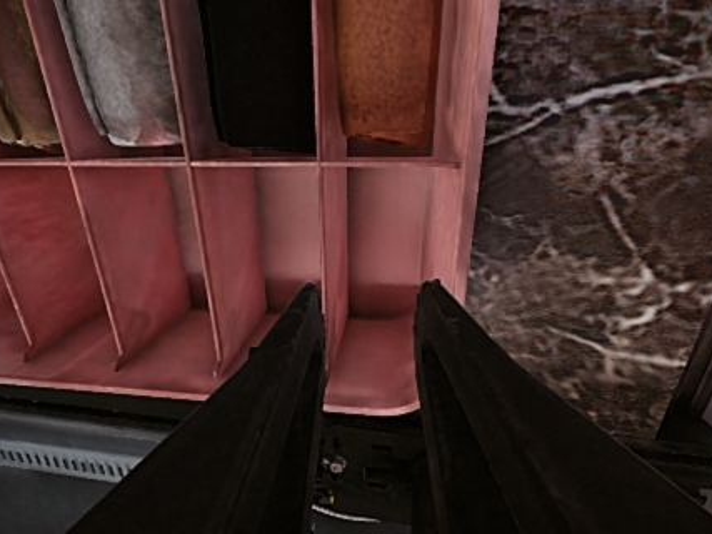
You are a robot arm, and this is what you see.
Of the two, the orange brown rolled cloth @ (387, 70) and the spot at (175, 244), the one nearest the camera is the orange brown rolled cloth @ (387, 70).
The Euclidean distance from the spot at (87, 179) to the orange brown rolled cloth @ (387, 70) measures 153 millimetres.
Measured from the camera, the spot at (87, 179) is 168 millimetres away.
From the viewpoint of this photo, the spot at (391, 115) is 142 millimetres away.
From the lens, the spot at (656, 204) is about 195 millimetres away.
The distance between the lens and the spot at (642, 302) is 214 millimetres.
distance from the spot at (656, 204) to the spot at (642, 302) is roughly 63 millimetres
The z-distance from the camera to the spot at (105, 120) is 162 millimetres.
